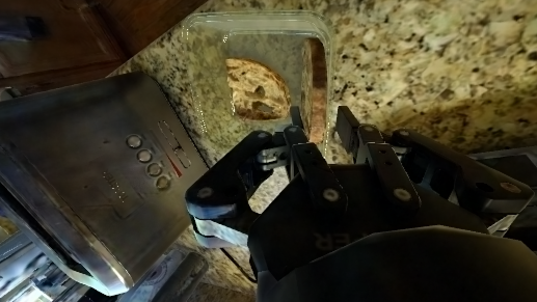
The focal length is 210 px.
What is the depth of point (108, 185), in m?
0.254
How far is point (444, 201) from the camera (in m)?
0.080
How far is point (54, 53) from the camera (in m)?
1.255
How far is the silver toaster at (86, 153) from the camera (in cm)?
24.9
